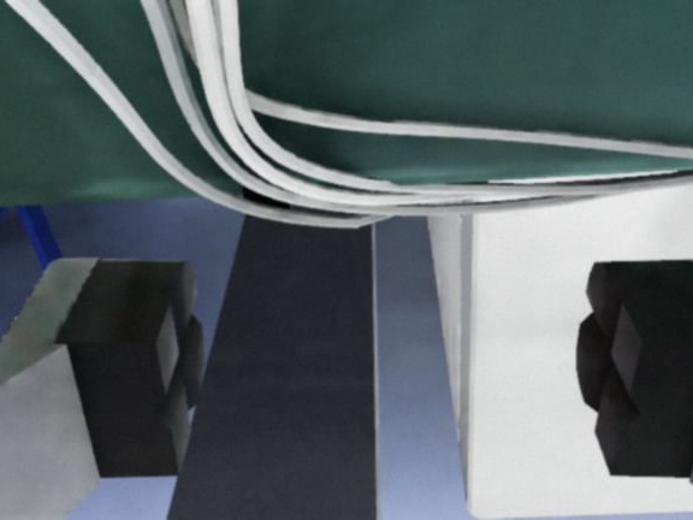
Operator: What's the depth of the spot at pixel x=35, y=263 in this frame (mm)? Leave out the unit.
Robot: 1142
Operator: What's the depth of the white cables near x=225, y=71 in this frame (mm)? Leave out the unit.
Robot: 175
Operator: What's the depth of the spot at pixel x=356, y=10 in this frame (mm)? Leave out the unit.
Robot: 214
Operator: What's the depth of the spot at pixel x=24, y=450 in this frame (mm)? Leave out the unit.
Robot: 72
